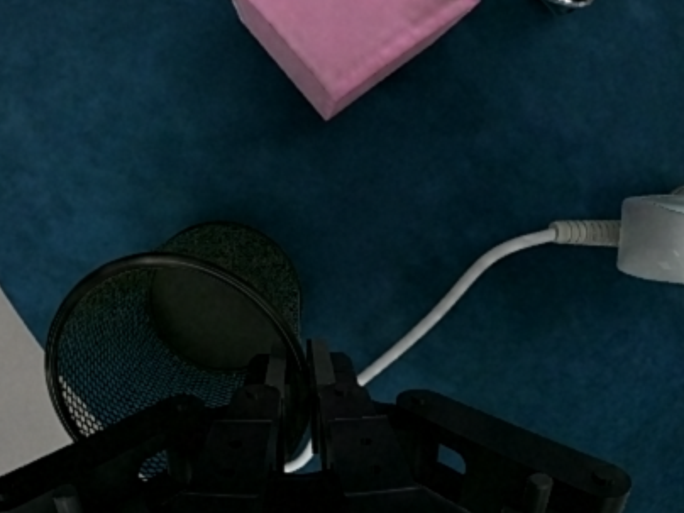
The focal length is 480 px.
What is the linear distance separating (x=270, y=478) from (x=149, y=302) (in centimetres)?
16.5

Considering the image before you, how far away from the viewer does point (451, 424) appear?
9.9 centimetres

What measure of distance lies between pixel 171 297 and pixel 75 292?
4.01 inches

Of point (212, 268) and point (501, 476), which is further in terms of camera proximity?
point (212, 268)

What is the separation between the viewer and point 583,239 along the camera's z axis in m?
0.20

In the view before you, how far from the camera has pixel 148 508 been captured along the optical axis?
92 millimetres

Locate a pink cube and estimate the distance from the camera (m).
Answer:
(364, 22), 0.158 m

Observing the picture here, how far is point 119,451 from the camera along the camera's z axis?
0.09 meters

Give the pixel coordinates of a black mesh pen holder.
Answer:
(205,270)

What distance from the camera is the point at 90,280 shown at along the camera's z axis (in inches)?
4.90

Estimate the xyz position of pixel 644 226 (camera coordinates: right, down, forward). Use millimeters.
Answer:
(131, -15, 181)

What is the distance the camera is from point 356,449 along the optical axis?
8.2 cm

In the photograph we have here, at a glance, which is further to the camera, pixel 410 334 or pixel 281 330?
pixel 410 334

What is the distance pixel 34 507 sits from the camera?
0.07 m

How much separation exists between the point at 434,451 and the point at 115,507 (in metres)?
0.07

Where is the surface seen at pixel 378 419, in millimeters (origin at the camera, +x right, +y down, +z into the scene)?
(8, 32, 92)

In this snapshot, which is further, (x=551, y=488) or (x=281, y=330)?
(x=281, y=330)

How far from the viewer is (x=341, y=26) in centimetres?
15.7

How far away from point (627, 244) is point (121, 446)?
0.21 metres
